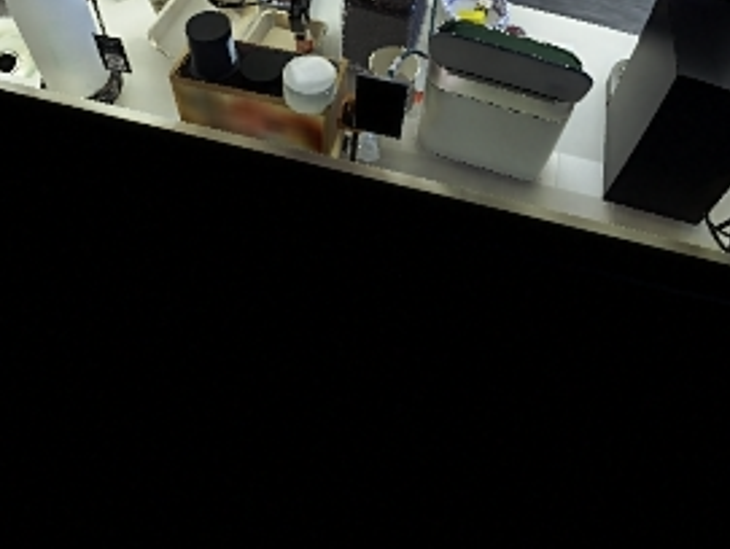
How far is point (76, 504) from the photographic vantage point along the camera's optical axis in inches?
62.23

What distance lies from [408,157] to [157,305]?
107.5 cm

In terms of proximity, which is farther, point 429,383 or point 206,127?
point 429,383

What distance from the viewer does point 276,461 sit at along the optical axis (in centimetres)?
169.5

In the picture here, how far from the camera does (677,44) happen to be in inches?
31.77

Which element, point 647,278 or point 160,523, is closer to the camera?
point 647,278

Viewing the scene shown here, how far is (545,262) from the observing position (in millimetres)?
1035

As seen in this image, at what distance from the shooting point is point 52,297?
6.035 ft

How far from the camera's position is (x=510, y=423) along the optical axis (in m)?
1.78

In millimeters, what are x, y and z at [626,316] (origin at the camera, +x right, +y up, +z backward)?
(504, -95, -1149)

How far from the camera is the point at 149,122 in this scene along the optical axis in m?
0.96

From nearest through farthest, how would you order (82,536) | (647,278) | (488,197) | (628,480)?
(488,197) → (647,278) → (82,536) → (628,480)

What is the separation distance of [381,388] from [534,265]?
85.4 centimetres

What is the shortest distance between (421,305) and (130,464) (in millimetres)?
962

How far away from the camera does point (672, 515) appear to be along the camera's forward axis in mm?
1673

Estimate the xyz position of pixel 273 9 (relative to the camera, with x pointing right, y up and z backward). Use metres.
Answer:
(-0.188, 0.562, -1.239)

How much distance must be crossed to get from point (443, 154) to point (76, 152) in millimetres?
705
